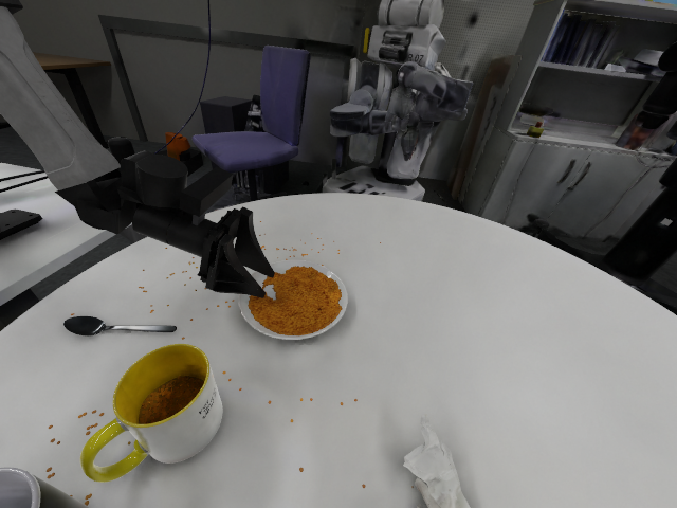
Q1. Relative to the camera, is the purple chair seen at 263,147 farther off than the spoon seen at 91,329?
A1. yes

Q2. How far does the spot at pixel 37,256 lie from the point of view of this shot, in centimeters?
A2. 47.8

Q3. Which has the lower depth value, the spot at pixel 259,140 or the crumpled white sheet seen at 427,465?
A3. crumpled white sheet seen at 427,465

